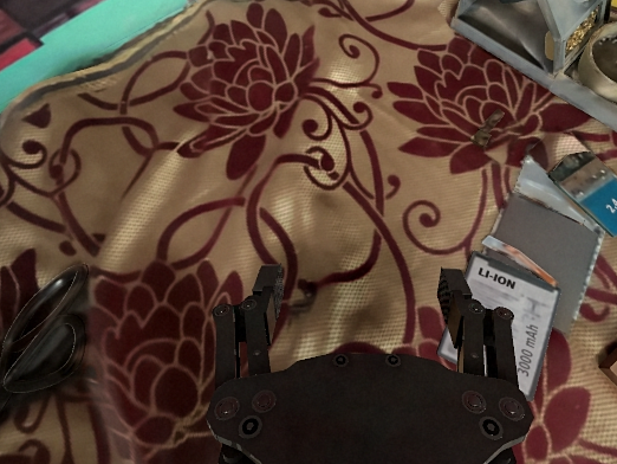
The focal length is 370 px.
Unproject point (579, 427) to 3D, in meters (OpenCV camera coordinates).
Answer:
(0.168, 0.120, 0.225)

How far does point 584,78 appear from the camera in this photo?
0.263m

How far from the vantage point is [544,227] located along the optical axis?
0.258 metres

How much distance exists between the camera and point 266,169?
0.296 meters

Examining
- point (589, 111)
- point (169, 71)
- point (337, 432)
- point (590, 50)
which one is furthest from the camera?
point (169, 71)

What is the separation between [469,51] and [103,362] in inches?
14.63

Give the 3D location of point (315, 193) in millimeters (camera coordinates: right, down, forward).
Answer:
(6, -30, 283)

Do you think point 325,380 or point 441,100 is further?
point 441,100

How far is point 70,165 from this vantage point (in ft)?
1.048

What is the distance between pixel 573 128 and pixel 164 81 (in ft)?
1.174

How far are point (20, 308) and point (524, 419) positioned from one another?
347mm

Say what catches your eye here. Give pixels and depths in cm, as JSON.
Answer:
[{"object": "grey rectangular sheet", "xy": [530, 223], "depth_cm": 26.0}, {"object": "blue circuit board", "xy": [589, 193], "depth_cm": 25.5}, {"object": "grey soldering iron stand", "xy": [518, 36], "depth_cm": 29.1}]

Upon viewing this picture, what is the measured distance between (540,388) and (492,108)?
21.2 cm

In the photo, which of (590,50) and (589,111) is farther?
(589,111)

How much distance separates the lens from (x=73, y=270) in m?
0.306

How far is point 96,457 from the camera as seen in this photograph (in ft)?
0.901

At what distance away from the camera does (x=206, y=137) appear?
12.78 inches

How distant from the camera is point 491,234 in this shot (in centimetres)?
26.3
